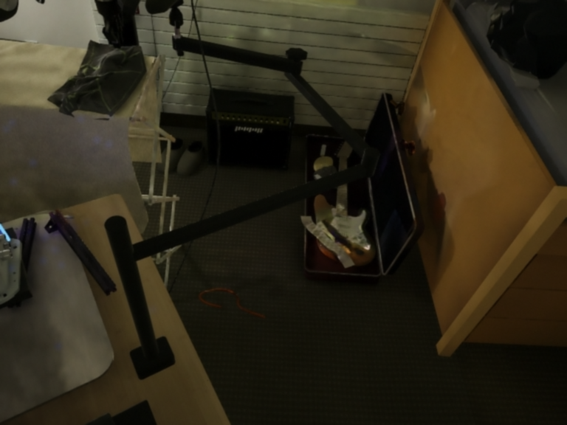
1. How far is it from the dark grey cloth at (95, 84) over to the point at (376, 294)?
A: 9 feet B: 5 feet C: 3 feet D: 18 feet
B
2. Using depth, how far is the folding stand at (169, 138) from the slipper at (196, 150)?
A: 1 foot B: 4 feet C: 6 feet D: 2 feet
B
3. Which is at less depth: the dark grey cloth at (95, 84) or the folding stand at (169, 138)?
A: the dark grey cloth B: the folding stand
A
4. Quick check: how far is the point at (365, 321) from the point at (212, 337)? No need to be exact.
2 feet.
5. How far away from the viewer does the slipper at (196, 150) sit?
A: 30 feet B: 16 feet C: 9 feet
C
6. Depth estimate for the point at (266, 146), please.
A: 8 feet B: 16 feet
A
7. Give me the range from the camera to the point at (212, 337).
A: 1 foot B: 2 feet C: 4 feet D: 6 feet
D
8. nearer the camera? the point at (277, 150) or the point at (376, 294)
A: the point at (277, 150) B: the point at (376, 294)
B
